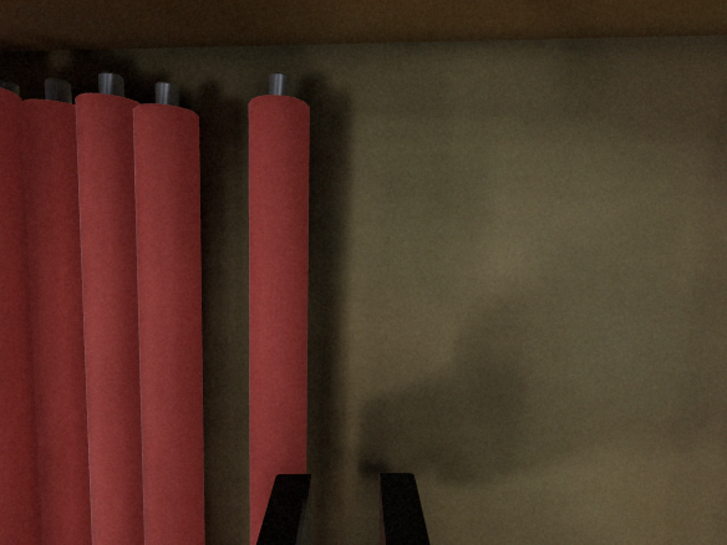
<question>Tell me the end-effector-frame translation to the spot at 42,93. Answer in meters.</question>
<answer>It's 0.085 meters left, 0.102 meters up and 0.022 meters forward in the gripper's frame.</answer>
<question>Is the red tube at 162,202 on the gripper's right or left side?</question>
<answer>Confirmed: left.</answer>
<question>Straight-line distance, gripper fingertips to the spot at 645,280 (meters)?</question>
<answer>I estimate 0.092 meters.</answer>
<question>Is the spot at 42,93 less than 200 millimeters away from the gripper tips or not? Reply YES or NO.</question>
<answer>YES</answer>
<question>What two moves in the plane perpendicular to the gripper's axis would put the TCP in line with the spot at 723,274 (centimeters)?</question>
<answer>To center the spot at 723,274 on the tool axis, the gripper moves 9.3 centimeters right and 5.4 centimeters up.</answer>
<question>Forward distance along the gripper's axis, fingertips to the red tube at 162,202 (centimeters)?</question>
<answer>0.5 centimeters.</answer>
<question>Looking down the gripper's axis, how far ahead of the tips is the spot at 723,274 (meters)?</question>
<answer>Estimated 0.008 meters.</answer>
